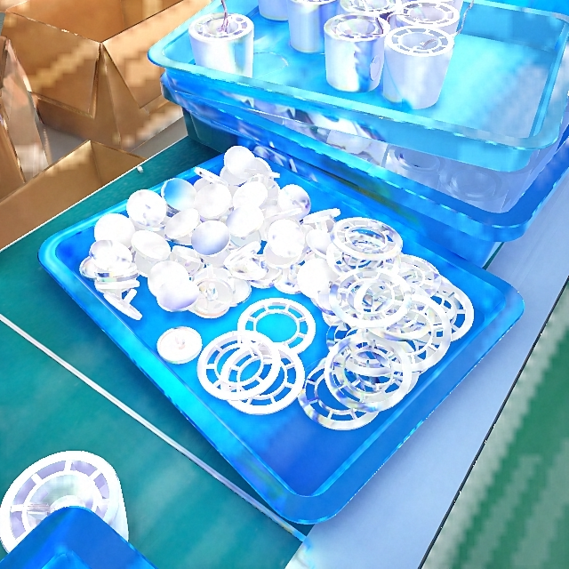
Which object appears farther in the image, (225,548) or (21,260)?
(21,260)

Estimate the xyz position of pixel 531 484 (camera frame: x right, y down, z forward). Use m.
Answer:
(0.156, 0.127, 0.361)

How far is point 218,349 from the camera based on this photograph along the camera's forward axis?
413mm

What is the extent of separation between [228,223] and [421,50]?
22.0cm

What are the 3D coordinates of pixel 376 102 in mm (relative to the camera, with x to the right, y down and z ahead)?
(84, -166, 522)

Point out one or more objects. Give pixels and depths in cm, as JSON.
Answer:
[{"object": "white grille ring", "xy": [362, 324], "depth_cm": 39.3}, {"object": "white disc", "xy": [110, 251], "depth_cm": 44.4}, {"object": "fan housing", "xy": [406, 64], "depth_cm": 48.2}]

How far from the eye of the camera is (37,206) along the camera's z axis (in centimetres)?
123.7

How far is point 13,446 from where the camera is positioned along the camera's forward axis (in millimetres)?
366

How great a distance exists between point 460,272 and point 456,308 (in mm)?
37

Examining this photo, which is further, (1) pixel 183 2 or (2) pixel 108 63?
(1) pixel 183 2

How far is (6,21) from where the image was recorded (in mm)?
1765

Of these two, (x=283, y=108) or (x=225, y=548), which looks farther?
(x=283, y=108)

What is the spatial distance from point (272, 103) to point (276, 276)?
15.6cm

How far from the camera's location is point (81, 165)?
1.315 m

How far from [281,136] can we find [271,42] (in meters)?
0.163

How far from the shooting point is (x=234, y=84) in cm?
50.2

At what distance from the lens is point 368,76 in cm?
52.2

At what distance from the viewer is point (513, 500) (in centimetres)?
35.3
